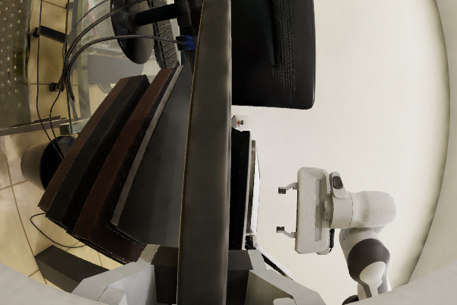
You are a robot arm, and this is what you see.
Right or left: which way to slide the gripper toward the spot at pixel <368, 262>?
right

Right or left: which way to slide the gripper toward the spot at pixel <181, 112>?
left

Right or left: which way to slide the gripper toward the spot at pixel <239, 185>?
right

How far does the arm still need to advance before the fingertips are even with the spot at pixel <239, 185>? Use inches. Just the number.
16.7

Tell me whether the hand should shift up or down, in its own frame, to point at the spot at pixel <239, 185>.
down

